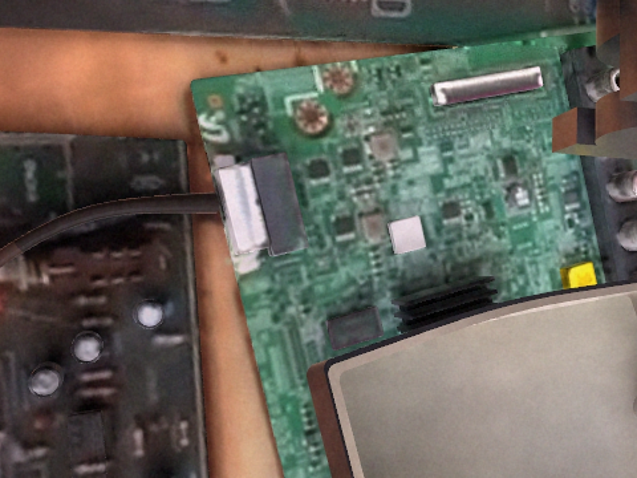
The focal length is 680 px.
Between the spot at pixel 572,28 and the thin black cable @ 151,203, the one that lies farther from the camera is the spot at pixel 572,28.
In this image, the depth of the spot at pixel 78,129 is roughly 167 millimeters.
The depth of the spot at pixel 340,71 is 181 millimeters.
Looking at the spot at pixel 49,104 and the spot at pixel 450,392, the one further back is the spot at pixel 49,104.
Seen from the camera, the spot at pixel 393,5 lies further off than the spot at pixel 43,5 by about 28 millimeters.
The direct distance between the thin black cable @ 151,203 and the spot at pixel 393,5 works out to 89 millimeters.
